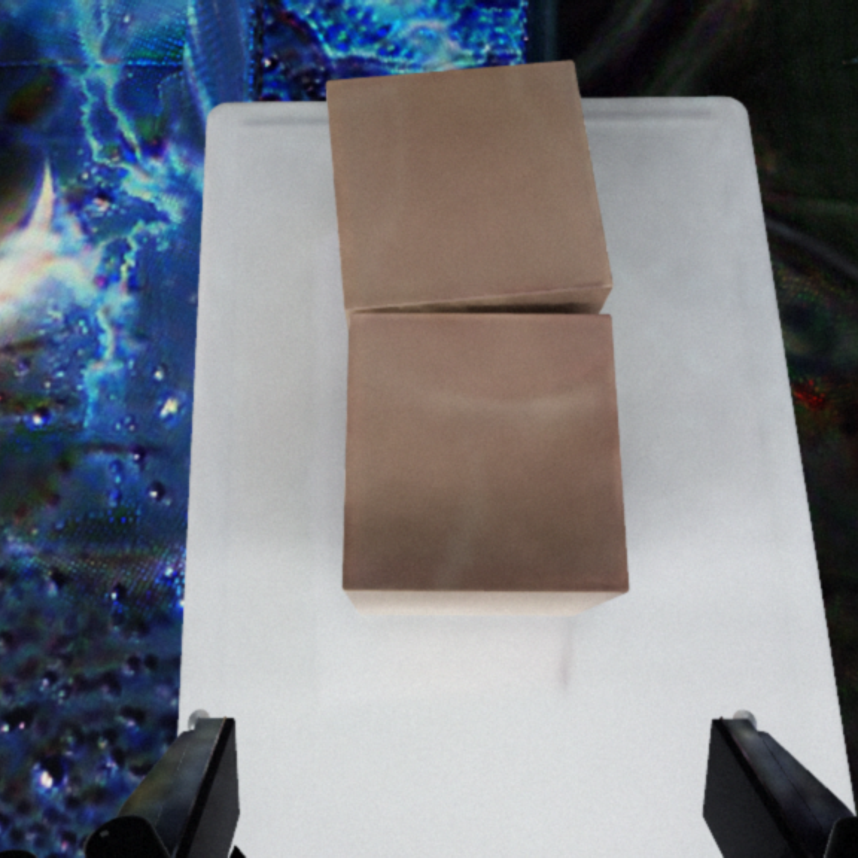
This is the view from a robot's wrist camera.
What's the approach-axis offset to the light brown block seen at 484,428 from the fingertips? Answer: 0.8 inches
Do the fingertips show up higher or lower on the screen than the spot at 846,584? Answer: Lower
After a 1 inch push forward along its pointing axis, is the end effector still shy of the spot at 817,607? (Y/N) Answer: Y
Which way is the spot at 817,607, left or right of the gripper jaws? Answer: Right
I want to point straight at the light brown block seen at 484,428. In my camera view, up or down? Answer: Up
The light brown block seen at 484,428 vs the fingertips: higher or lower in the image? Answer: Higher
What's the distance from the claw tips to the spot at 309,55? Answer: 17.4 inches
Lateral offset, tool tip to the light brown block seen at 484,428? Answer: 0.2 inches to the right
